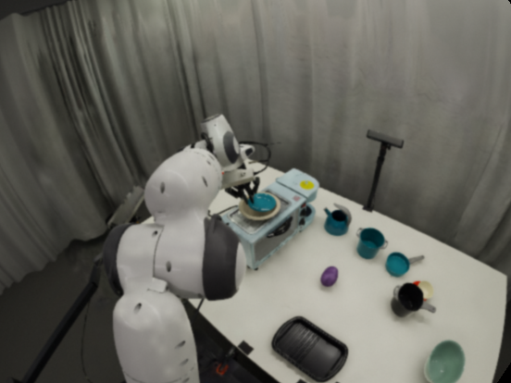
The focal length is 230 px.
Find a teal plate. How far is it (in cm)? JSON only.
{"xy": [260, 204], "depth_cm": 86.2}
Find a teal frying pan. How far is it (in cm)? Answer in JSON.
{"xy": [396, 260], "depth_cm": 76.9}
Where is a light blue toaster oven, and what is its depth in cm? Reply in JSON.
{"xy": [270, 234], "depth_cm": 80.3}
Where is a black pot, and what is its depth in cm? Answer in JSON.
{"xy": [410, 296], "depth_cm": 61.4}
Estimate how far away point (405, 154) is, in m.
0.916
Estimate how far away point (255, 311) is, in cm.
75.6
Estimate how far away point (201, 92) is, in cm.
195.9
